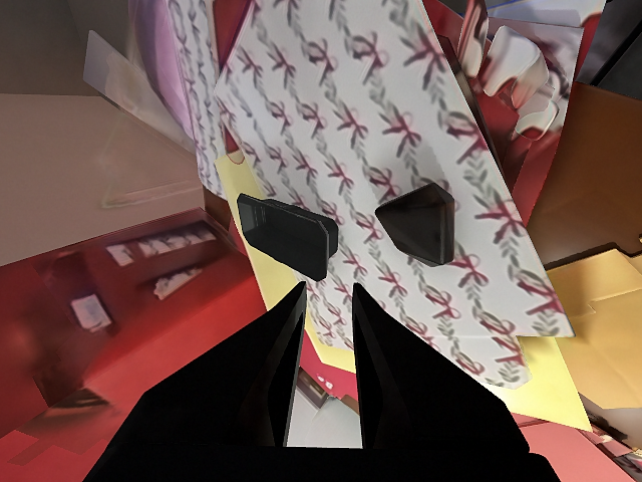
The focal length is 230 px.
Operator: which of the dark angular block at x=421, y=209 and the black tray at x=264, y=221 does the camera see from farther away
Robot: Given the dark angular block at x=421, y=209 and the black tray at x=264, y=221, the farther one from the lens is the black tray.
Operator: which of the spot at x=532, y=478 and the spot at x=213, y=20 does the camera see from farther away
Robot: Given the spot at x=532, y=478 and the spot at x=213, y=20, the farther one from the lens is the spot at x=213, y=20.
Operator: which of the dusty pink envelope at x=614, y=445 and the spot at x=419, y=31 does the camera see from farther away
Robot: Given the dusty pink envelope at x=614, y=445 and the spot at x=419, y=31, the farther one from the lens is the dusty pink envelope at x=614, y=445.
